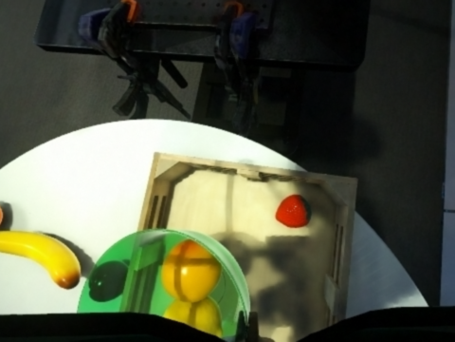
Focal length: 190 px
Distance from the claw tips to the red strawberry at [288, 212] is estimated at five inches.
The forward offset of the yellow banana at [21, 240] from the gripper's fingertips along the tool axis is six inches.
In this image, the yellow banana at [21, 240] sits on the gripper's left.
